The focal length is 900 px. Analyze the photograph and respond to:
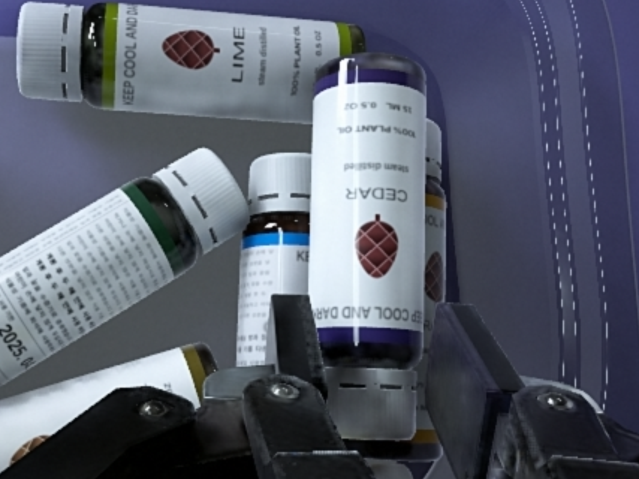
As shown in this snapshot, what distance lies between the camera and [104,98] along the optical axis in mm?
200

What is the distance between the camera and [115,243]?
0.187m

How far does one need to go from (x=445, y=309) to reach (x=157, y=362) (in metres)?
0.062

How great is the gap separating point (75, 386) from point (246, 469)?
0.074 metres

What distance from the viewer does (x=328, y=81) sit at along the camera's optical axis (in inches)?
7.40

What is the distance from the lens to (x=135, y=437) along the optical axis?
4.47 inches

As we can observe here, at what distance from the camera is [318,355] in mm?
147

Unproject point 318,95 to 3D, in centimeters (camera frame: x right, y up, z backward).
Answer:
(0.0, 3.0, -19.1)

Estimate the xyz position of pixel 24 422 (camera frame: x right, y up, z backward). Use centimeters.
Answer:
(-6.0, -3.7, -17.8)

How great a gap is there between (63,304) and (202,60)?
0.202 ft

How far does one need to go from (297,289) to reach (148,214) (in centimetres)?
3.6

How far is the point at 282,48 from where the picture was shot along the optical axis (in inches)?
7.98

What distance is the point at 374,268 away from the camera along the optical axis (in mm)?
177

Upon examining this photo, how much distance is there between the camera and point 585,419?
12.9 cm

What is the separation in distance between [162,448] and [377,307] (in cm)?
7.0

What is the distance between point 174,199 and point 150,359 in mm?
35

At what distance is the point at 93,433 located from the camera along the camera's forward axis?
11.4 centimetres

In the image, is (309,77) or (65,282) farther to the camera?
(309,77)

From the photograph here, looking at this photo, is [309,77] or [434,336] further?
[309,77]

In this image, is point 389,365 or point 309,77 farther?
point 309,77

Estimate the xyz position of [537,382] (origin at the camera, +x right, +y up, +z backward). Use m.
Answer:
(0.036, -0.024, -0.152)
